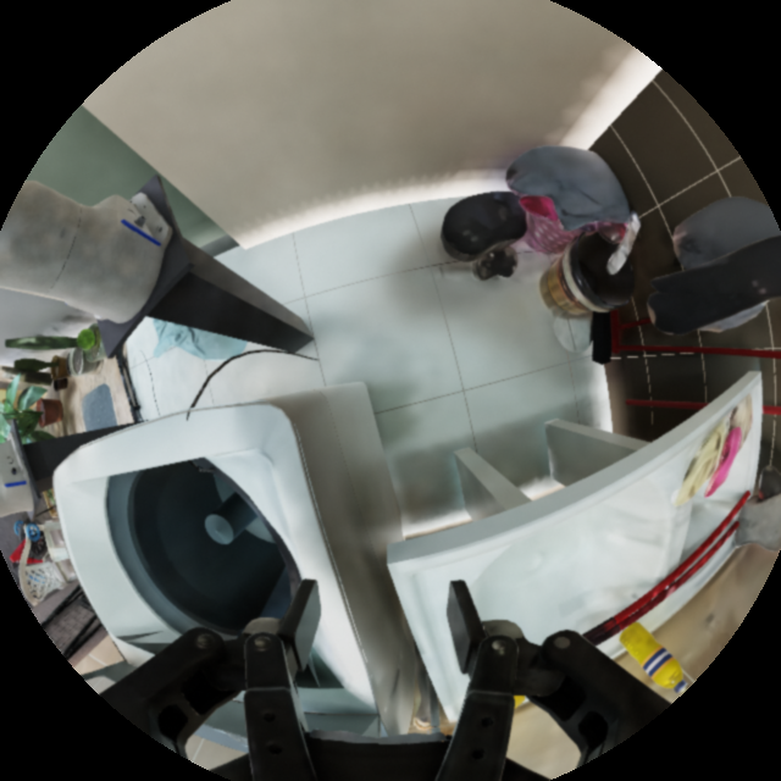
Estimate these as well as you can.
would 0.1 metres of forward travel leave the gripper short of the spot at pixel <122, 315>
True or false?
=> true
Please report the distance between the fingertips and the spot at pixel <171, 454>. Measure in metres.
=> 0.339 metres
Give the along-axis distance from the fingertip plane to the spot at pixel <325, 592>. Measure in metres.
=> 0.153 metres
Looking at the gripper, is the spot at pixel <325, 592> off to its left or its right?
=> left
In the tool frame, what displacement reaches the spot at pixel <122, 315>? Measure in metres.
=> left: 0.355 metres, up: 0.191 metres and forward: 0.154 metres
